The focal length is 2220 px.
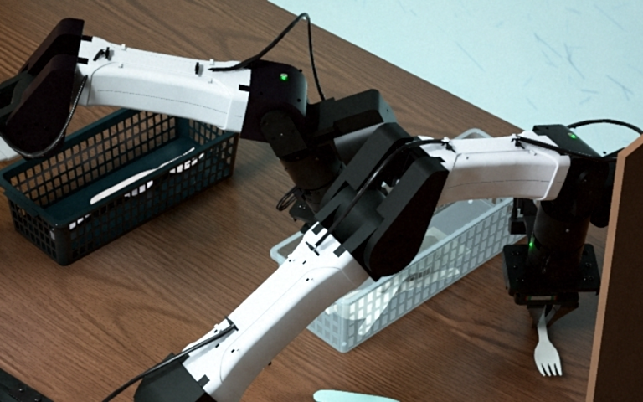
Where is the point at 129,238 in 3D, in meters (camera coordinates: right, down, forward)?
(-0.227, 0.044, 2.621)

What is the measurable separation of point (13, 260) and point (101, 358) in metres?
0.199

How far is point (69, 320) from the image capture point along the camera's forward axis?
98.72 inches

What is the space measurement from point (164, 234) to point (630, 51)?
0.590 metres

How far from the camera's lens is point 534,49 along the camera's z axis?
272.0cm

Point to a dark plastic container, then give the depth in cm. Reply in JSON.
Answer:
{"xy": [140, 208], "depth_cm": 266.2}

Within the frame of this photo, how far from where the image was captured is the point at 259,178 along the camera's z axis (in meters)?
2.714

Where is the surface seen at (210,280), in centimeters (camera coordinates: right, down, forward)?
(-12.8, 9.1, 256.6)

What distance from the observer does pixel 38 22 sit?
2.966 meters

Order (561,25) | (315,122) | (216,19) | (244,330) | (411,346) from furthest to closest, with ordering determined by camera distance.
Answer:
(216,19) > (561,25) > (411,346) > (315,122) > (244,330)

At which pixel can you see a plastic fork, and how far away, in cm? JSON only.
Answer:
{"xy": [545, 355], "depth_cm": 246.5}

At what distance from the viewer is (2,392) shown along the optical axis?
2398mm

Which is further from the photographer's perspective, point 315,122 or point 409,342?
point 409,342

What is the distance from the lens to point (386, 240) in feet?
7.084

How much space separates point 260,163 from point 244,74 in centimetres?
43.8

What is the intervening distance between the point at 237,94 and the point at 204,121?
0.052m

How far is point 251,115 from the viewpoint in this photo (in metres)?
2.298

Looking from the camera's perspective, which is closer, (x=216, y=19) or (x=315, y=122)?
(x=315, y=122)

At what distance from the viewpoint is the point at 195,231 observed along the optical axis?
2.633 meters
